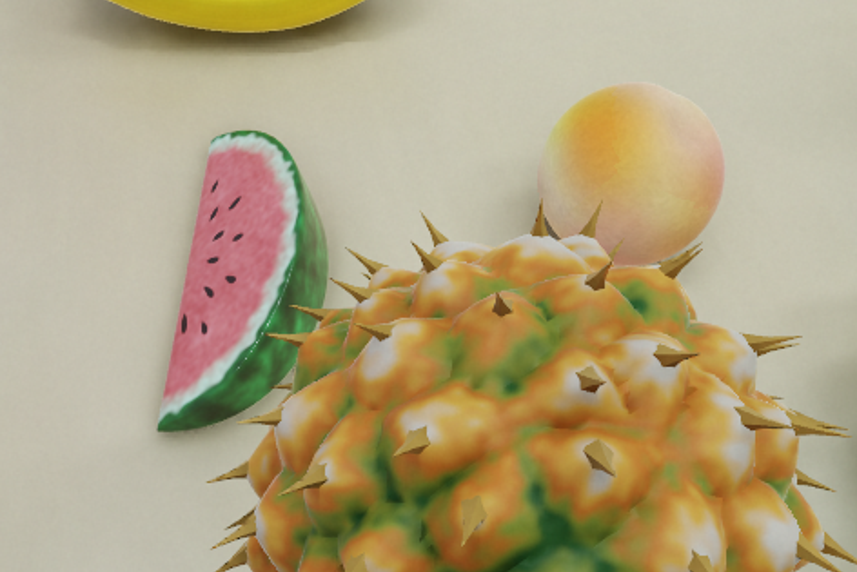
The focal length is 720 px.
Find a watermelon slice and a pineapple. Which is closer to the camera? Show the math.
Watermelon slice: pixel (244, 256), depth ≈ 29.5 cm
Pineapple: pixel (476, 540), depth ≈ 8.2 cm
Comparison: 8.2 < 29.5
Closer: pineapple
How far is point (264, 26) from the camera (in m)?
0.384
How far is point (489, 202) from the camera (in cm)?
34.7
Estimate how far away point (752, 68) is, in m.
0.409
